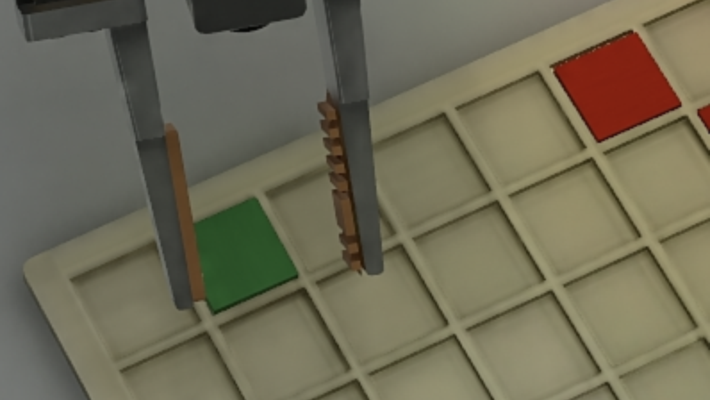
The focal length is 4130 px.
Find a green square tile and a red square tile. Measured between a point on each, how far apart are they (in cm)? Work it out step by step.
Green square tile: at (243, 247), depth ≈ 107.2 cm
Red square tile: at (610, 91), depth ≈ 109.0 cm
Difference in the image plane ≈ 10.6 cm
Depth difference = 109.0 - 107.2 = 1.8 cm
Straight-line distance = sqrt(difference in the image plane^2 + depth difference^2) = sqrt(10.6^2 + 1.8^2) = 10.8 cm
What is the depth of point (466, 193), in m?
1.081
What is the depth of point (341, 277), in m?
1.071
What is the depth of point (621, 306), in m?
1.064
